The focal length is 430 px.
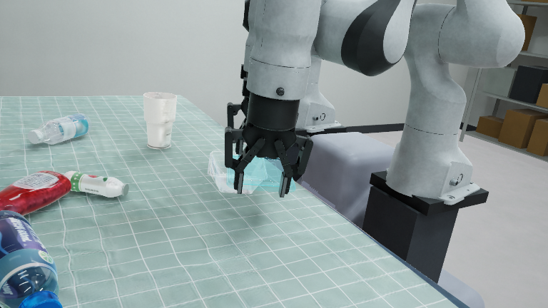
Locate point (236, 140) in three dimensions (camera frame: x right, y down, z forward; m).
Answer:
(-0.057, -0.021, 0.652)

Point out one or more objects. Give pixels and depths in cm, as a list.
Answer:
- red ketchup bottle (38, 187): 70.6 cm
- white cup (160, 122): 102.7 cm
- clear plastic bottle (56, 131): 98.5 cm
- small white bottle (88, 185): 77.6 cm

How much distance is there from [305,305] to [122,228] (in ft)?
1.064

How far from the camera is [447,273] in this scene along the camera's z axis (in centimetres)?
138.6

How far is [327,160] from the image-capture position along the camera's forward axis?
3.792 ft

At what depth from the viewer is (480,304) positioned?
1.284m

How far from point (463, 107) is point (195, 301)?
0.644m

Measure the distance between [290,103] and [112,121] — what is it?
0.788 meters

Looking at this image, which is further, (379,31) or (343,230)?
(343,230)

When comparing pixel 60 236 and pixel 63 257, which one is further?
pixel 60 236

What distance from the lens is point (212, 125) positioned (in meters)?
1.311

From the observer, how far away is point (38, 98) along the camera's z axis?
1.375 meters

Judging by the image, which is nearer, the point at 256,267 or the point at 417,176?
the point at 256,267

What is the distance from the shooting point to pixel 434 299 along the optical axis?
61.3 cm

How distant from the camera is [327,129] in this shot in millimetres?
1327

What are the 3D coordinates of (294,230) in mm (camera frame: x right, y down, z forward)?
(36, 135, 753)

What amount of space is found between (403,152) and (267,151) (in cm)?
38.9

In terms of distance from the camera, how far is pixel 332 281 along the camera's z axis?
0.623 metres
